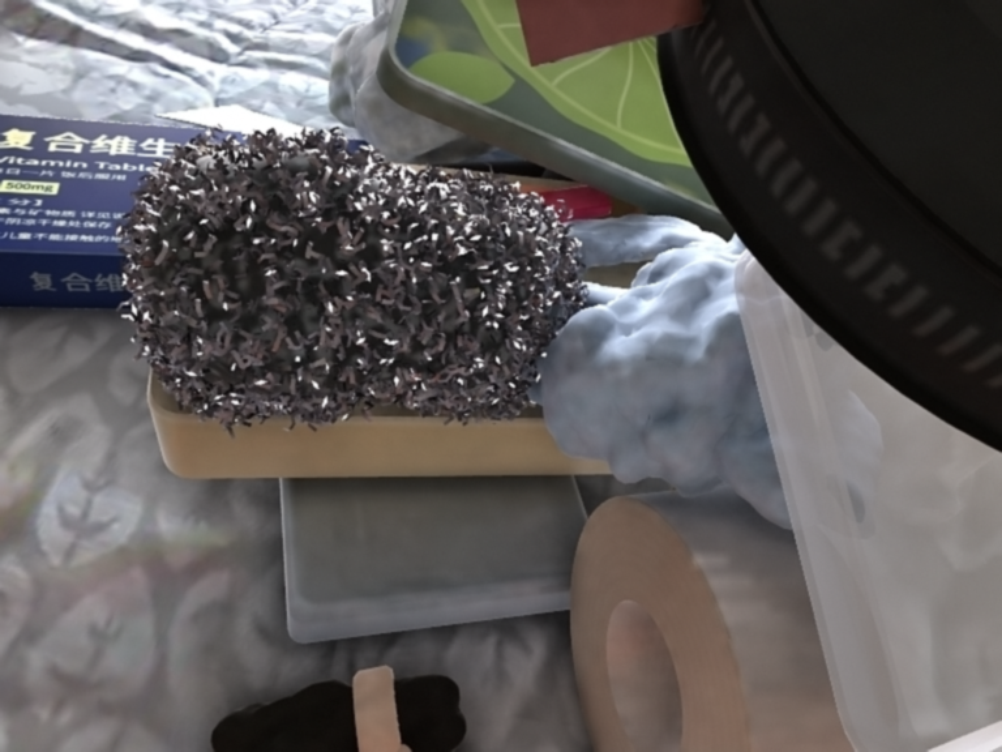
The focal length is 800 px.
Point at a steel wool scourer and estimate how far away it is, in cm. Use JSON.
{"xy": [347, 272], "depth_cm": 10.3}
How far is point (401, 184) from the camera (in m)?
0.107
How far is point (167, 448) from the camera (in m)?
0.135
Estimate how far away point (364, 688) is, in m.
0.125
